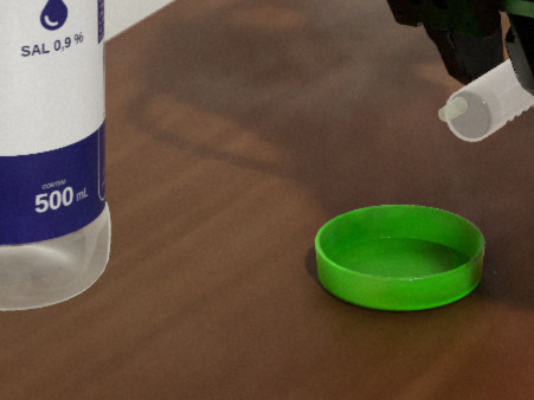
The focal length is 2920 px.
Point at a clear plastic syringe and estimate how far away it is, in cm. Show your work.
Pixel: (474, 124)
Edges: (471, 81), (500, 126)
Apparent size = √((500 − 471)² + (126 − 81)²) = 54 px
Real size ≈ 1.8 cm
Distance from the camera = focal length × real size ÷ apparent size = 2920 × 1.8 ÷ 54 = 97.3 cm
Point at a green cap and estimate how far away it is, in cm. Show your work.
Pixel: (433, 263)
Edges: (316, 257), (482, 257)
Apparent size = 482 − 316 = 166 px
Real size ≈ 5.6 cm
Distance from the camera = focal length × real size ÷ apparent size = 2920 × 5.6 ÷ 166 = 98.5 cm
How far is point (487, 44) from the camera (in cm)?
102.6
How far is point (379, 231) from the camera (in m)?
1.017
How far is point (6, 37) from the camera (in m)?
0.925
